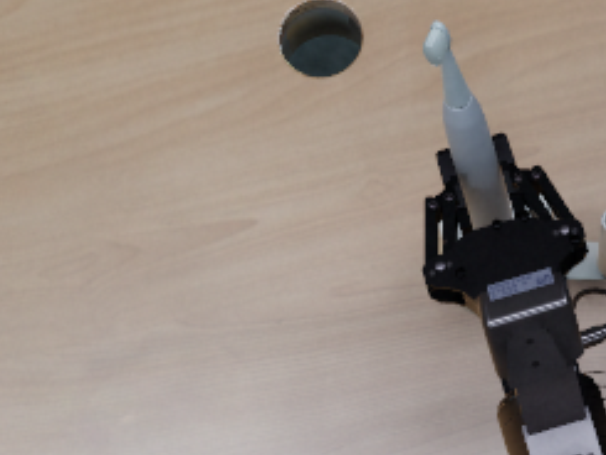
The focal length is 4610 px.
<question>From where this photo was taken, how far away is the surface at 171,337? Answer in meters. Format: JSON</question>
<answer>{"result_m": 2.71}</answer>
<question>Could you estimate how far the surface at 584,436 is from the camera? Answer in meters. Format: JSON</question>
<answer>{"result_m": 2.40}</answer>
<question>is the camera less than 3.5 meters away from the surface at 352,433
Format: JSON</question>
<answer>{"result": true}</answer>
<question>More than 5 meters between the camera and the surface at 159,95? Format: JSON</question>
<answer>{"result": false}</answer>
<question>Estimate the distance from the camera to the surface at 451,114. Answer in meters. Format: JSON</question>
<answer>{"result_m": 2.45}</answer>
